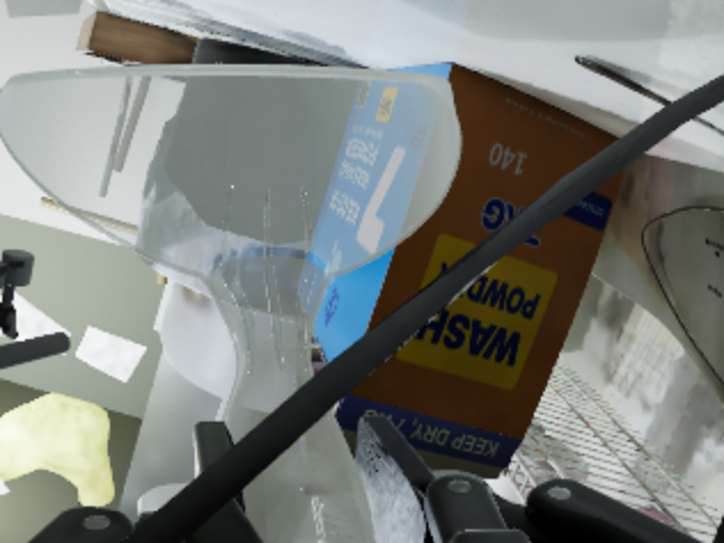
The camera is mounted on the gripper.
For the clear dust pan @ 234,145 and the spot at 466,124, which is farther from the camera? -> The spot at 466,124 is the farther one.
Depth of the spot at 622,372 from the viewer, in millimetres? -> I'd say 1087mm.
From the camera, how far is the spot at 489,317, in millimetres? -> 524mm or so.
So how much further back is the spot at 571,250 than the spot at 624,58, then, in millimetres? -> Roughly 246mm farther from the camera.
